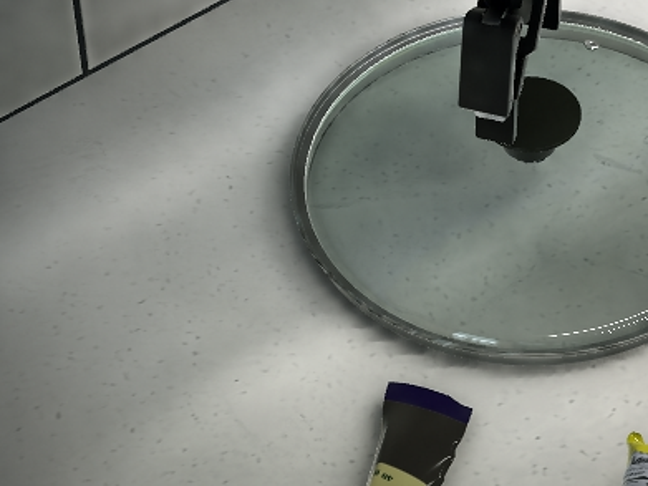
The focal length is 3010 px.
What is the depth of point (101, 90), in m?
1.808
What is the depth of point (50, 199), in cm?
174.7
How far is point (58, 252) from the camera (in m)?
1.719
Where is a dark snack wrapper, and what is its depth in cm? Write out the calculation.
Pixel: (421, 438)
Edge pixels: (381, 433), (455, 448)
Size in the image = √((455 - 381)² + (448 - 433)²) = 76 px
Actual size ≈ 4.1 cm
Distance from the camera = focal length × actual size / size in the image = 3010 × 4.1 / 76 = 162.4 cm
